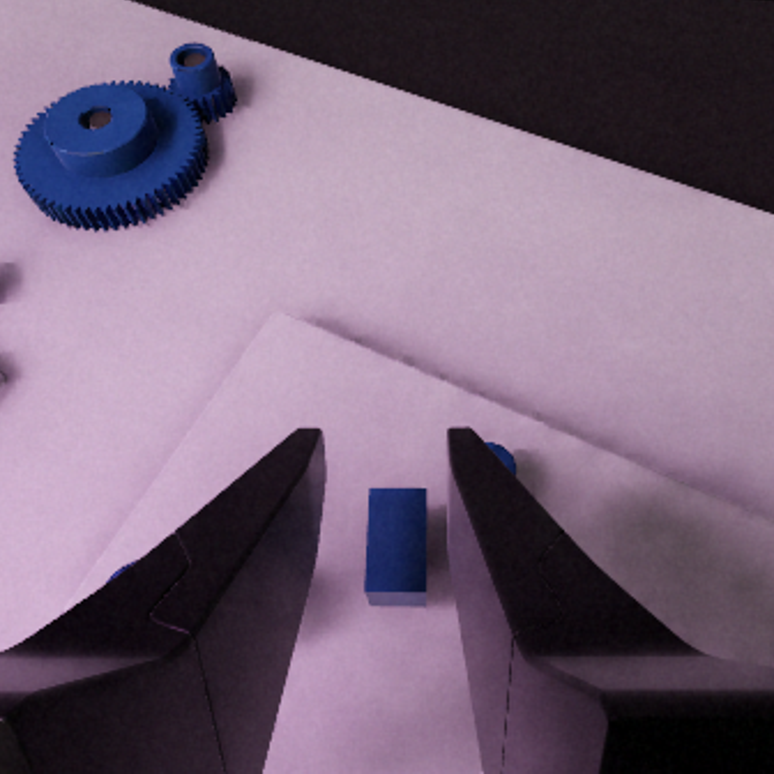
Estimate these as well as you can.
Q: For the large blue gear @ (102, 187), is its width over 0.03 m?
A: Yes.
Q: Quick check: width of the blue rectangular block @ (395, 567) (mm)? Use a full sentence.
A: The estimated width of the blue rectangular block @ (395, 567) is 12 mm.
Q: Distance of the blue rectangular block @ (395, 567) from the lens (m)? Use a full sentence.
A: The distance between the lens and the blue rectangular block @ (395, 567) is 0.133 m.
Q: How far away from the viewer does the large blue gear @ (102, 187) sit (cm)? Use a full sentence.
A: The estimated depth of the large blue gear @ (102, 187) from the camera is 22.1 cm.
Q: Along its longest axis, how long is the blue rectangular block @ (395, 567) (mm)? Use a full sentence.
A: At its longest, the blue rectangular block @ (395, 567) measures roughly 23 mm.
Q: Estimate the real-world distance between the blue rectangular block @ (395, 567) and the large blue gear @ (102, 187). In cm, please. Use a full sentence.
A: The large blue gear @ (102, 187) lies at a distance from the blue rectangular block @ (395, 567) of about 16.4 cm.
